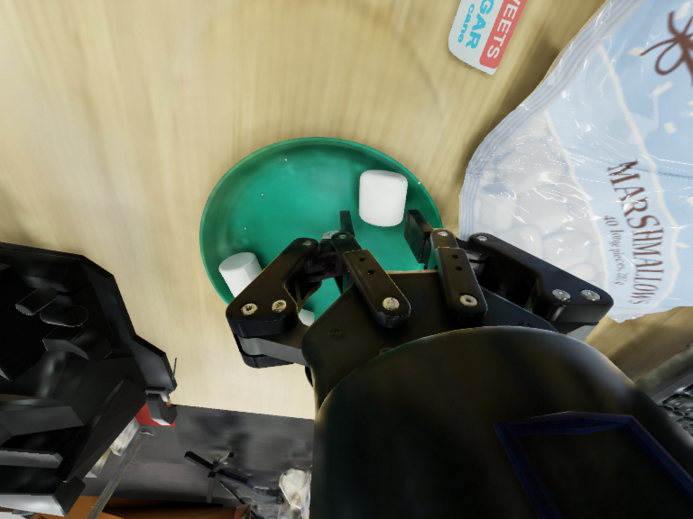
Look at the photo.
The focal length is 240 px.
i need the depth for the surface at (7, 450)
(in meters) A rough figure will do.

About 0.20 m from the camera.

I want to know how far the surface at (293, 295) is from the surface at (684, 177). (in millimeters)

Somewhere around 177 mm.

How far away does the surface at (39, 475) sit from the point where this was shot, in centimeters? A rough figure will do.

20 cm.

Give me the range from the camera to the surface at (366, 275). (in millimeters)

About 90 mm from the camera.

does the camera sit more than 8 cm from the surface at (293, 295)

yes

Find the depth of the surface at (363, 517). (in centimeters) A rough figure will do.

Looks like 3 cm.

